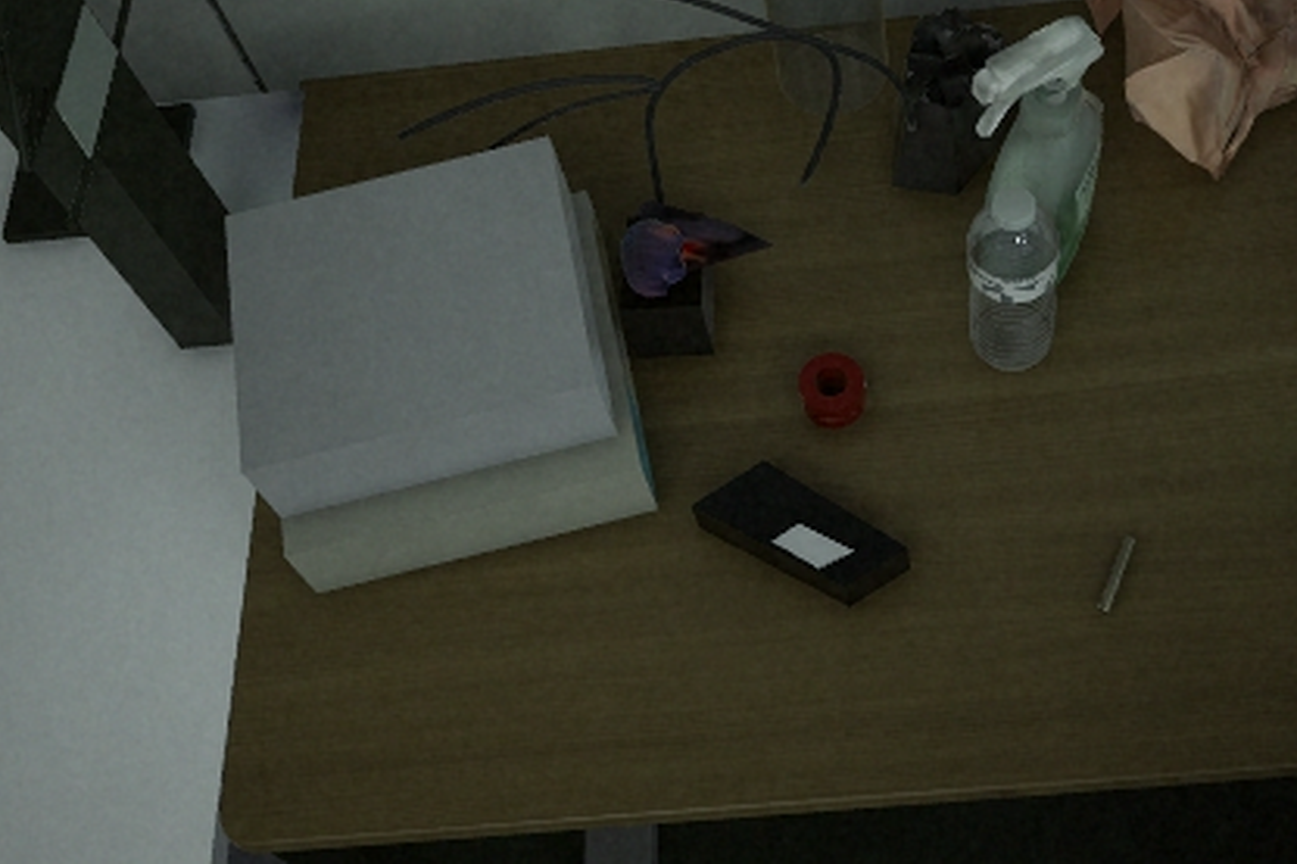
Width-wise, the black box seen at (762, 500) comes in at 0.2 ft.
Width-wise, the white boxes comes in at 0.8 ft.
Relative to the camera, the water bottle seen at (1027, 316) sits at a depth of 4.0 ft.
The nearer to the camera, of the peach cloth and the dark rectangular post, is the dark rectangular post.
